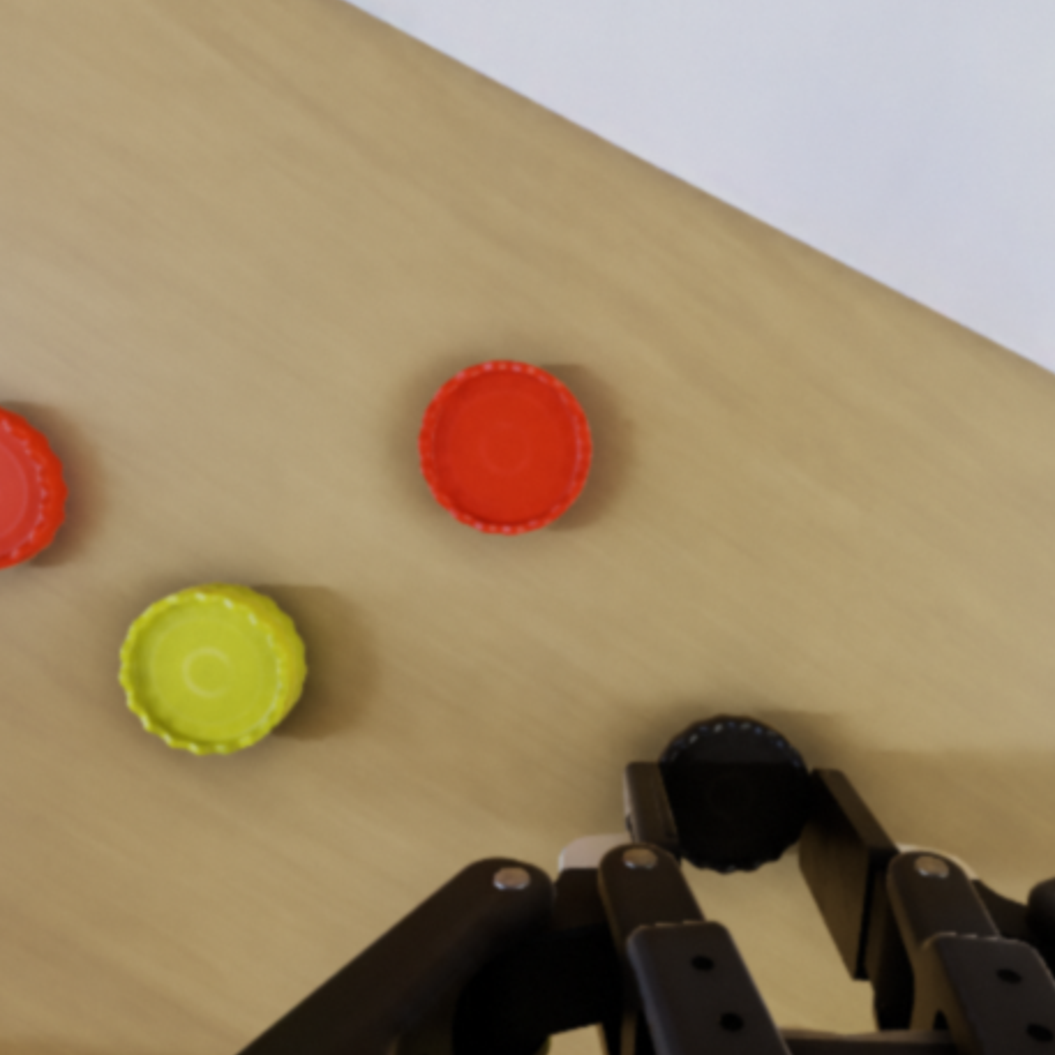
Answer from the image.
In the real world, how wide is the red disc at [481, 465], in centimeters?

3.2 centimeters.

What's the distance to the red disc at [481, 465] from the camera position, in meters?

0.155 meters.

